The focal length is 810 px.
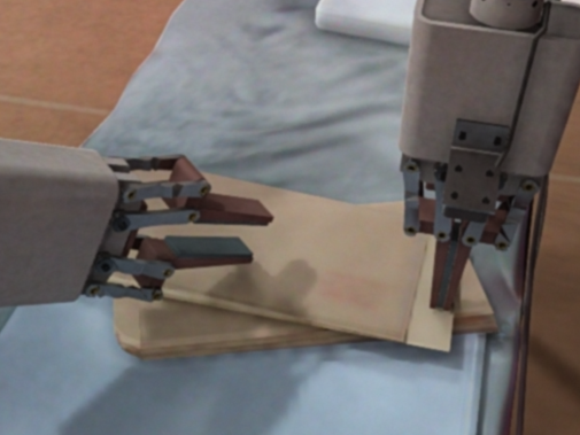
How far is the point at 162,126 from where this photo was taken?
69.8 cm

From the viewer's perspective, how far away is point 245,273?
540 mm

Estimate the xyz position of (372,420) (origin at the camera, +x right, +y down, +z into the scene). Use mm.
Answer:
(49, 121, 477)

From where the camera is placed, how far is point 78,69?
5.225 feet

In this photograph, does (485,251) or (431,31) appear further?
(485,251)

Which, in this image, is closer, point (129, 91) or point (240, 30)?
point (129, 91)

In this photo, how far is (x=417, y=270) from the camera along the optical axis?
0.550m

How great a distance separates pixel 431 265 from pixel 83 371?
0.788 feet

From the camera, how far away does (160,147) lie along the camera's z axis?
0.675m

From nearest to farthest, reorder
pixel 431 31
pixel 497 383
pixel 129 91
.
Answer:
pixel 431 31, pixel 497 383, pixel 129 91

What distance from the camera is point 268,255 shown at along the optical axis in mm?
554

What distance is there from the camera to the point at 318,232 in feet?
1.881

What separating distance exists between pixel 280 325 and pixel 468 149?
0.172 meters

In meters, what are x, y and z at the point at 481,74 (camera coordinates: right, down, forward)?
(0.095, -0.071, 0.401)

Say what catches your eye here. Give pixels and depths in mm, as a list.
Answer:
- large paper sheet (306, 425): 474 mm
- tan envelope (428, 331): 512 mm
- white power bank (394, 16): 796 mm

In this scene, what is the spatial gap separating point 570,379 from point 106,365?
2.455 feet

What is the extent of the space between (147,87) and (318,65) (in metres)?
0.162

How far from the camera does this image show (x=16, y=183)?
0.381m
